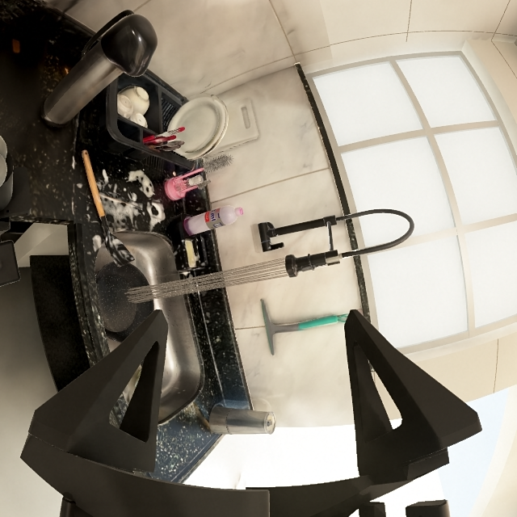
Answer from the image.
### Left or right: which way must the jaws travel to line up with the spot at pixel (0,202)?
Left.

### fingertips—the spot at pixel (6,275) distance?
249 mm.

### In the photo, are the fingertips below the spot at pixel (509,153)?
Yes.

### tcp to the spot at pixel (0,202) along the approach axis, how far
89 mm.

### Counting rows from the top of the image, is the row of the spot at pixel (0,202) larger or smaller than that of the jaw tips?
Smaller.

